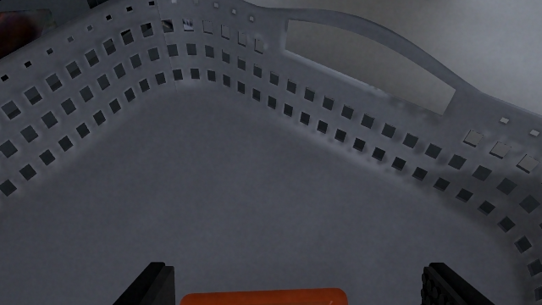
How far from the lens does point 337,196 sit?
0.22 m

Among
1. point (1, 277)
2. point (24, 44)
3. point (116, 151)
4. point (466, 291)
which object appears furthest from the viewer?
point (24, 44)

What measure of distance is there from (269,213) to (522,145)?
0.405ft

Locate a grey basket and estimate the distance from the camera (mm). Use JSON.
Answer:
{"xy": [354, 223], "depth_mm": 208}

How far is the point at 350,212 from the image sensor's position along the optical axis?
0.21m

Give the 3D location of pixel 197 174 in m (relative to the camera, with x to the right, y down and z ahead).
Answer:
(-0.043, 0.013, 0.228)

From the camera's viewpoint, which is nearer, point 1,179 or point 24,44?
point 1,179

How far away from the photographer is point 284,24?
0.666 feet

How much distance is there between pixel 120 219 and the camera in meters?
0.21

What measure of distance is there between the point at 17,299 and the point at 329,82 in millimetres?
186

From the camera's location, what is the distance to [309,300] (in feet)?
0.56

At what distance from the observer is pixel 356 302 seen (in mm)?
183

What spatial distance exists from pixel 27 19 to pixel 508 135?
0.32 m

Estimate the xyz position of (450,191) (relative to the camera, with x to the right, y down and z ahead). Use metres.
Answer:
(0.093, 0.020, 0.202)

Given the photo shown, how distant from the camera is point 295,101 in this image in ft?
0.75

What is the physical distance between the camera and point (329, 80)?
8.16 inches

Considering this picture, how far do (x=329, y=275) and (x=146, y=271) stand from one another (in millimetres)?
106

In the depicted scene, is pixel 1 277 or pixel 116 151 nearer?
pixel 1 277
